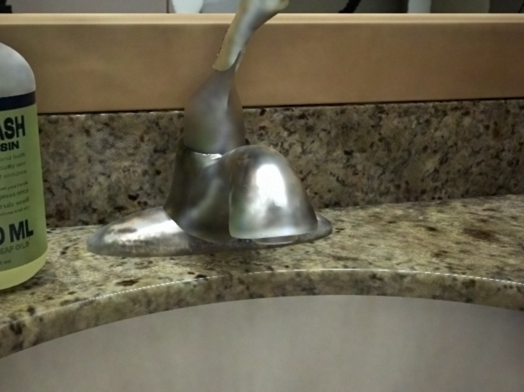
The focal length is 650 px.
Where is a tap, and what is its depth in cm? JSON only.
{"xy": [207, 208], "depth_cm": 36.8}
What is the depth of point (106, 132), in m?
0.44
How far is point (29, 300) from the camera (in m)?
0.34
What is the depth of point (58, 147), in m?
0.43
